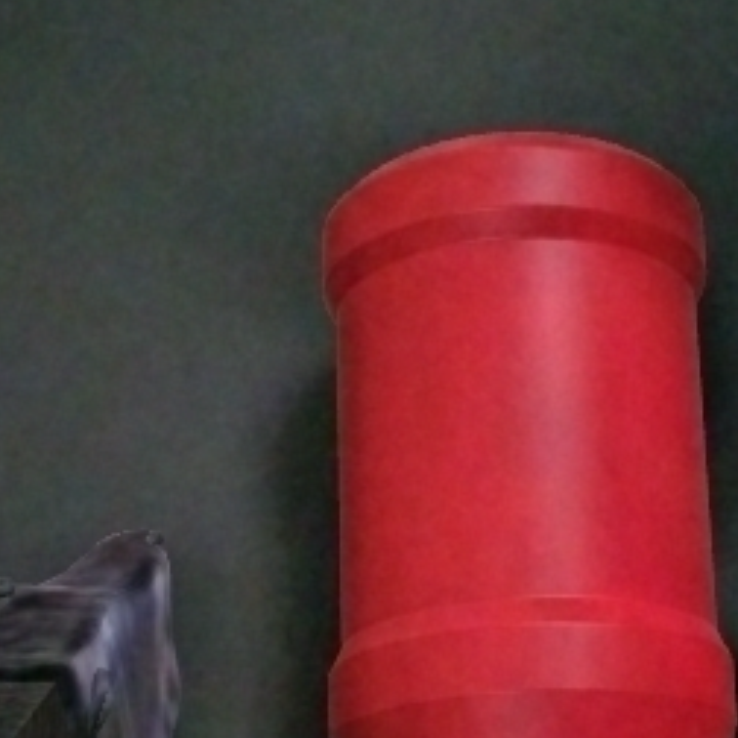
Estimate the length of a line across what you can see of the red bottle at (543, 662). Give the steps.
True span ≈ 2.9 cm
Opposite edges: (331, 669), (732, 657)
Apparent span = √((732 - 331)² + (669 - 657)²) = 401 px
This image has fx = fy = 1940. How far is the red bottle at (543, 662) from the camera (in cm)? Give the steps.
Distance from the camera = focal length · true span / apparent span = 1940 · 2.9 / 401 = 14.0 cm
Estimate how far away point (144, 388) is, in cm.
16.9
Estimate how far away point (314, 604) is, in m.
0.163
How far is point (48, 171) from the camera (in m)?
0.175
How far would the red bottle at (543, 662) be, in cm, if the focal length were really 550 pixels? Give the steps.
Distance from the camera = focal length · true span / apparent span = 550 · 2.9 / 401 = 4.0 cm
